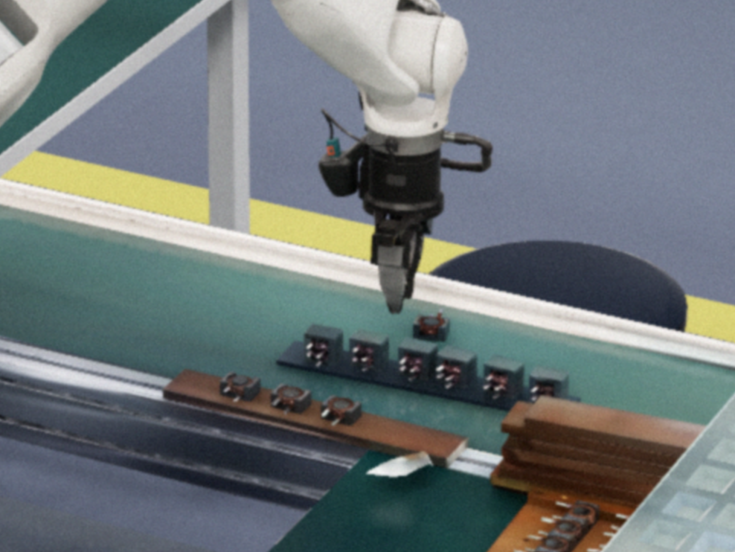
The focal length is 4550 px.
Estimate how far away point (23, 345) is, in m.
4.500
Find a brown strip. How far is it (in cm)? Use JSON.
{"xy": [397, 439], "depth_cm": 430.5}
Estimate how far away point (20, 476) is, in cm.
578.8
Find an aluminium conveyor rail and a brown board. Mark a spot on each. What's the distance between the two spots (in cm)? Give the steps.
Aluminium conveyor rail: at (75, 394), depth ≈ 444.8 cm
Brown board: at (601, 490), depth ≈ 418.6 cm
Difference across the image ≈ 50.4 cm
Depth difference = 444.8 - 418.6 = 26.2 cm
Total distance = sqrt(difference across the image^2 + depth difference^2) = sqrt(50.4^2 + 26.2^2) = 56.8 cm
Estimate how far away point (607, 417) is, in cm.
419.0
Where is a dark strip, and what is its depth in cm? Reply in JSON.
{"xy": [433, 389], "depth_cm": 440.3}
